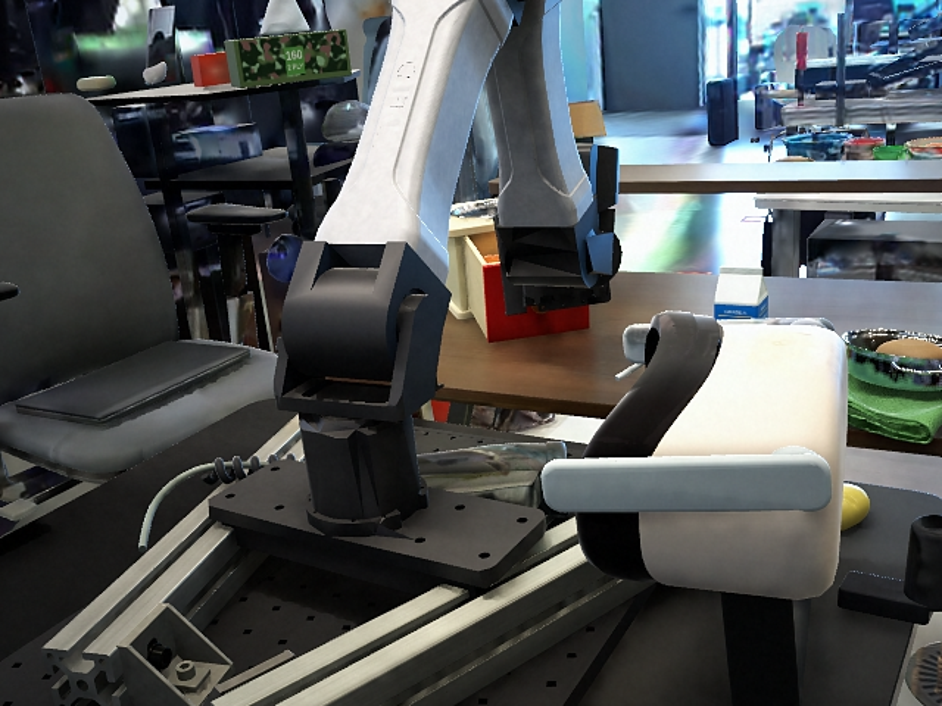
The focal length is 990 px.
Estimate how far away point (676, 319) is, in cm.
52.2
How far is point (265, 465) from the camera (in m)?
0.650
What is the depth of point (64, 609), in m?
0.620
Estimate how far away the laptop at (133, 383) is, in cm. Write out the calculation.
Real size ≈ 36.6 cm
Opposite edges: (49, 419), (227, 345)
Size in pixels = √((227 − 49)² + (419 − 345)²) = 193 px
Depth = focal length × real size / size in pixels = 990 × 36.6 / 193 = 187.7 cm
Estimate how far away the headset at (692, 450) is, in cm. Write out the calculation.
Real size ≈ 10.7 cm
Opposite edges: (587, 444), (844, 461)
Size in pixels = √((844 − 587)² + (461 − 444)²) = 258 px
Depth = focal length × real size / size in pixels = 990 × 10.7 / 258 = 41.1 cm
